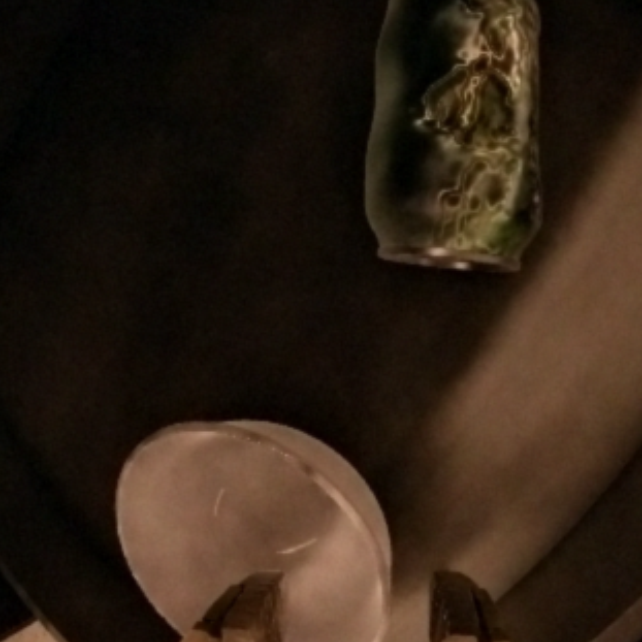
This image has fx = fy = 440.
[request] Estimate depth: the can at 430,108.
[reply] 132 millimetres.
[request] How long would a straight line from the spot at pixel 275,226 to the can at 430,108 be?
[reply] 108 millimetres.
[request] Could you work out the distance between the spot at pixel 56,581 and the spot at pixel 519,356?
[reply] 329 millimetres.
[request] How far would I have to move to get from the spot at pixel 451,145 to the spot at pixel 221,341 in a straight line?
[reply] 157 millimetres.
[request] distance from camera to the spot at pixel 395,275?
[reply] 199 millimetres.
[request] Figure out the depth difference between the spot at pixel 275,226 and the closer spot at pixel 451,145
[reply] 93 millimetres.
